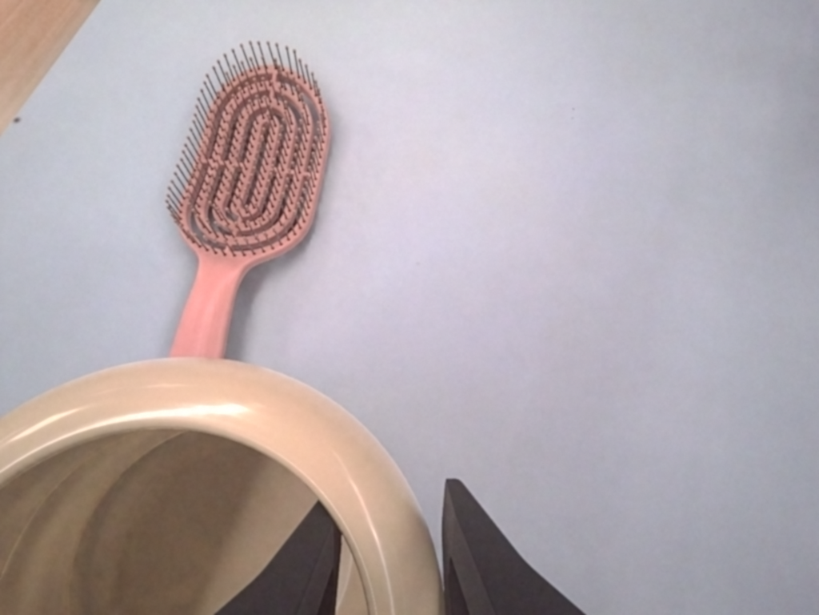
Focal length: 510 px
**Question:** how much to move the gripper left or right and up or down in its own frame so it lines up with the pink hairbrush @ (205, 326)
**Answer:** It's 87 millimeters to the left and 18 millimeters down.

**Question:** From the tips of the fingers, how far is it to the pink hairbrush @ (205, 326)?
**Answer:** About 158 millimeters from the pink hairbrush @ (205, 326).

